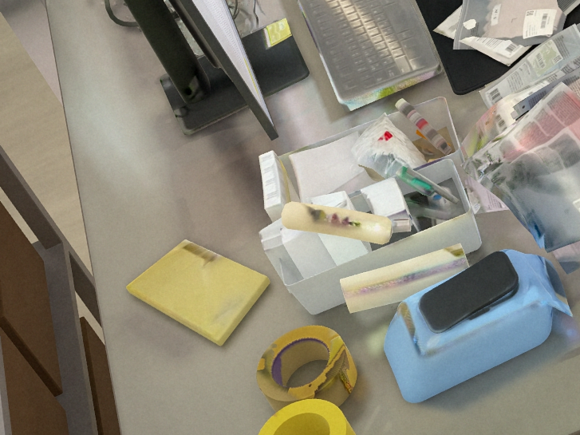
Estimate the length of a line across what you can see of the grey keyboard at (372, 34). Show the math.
True span ≈ 16.0 cm
Edges: (319, 57), (418, 16)
Span in pixels = √((418 − 319)² + (57 − 16)²) = 107 px
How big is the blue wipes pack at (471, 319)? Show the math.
True span ≈ 24.0 cm
Edges: (388, 360), (560, 277)
Span in pixels = √((560 − 388)² + (360 − 277)²) = 191 px
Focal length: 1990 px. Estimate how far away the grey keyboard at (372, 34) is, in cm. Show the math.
Distance from the camera = focal length × true span ÷ span in pixels = 1990 × 16.0 ÷ 107 = 297.6 cm
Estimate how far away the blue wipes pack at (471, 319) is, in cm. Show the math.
Distance from the camera = focal length × true span ÷ span in pixels = 1990 × 24.0 ÷ 191 = 250.1 cm
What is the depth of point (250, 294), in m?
2.680
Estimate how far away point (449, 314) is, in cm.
245.6
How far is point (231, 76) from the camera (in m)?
2.649
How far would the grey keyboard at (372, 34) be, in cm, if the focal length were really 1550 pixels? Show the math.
Distance from the camera = focal length × true span ÷ span in pixels = 1550 × 16.0 ÷ 107 = 231.8 cm
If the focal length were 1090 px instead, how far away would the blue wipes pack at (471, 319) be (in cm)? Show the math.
Distance from the camera = focal length × true span ÷ span in pixels = 1090 × 24.0 ÷ 191 = 137.0 cm
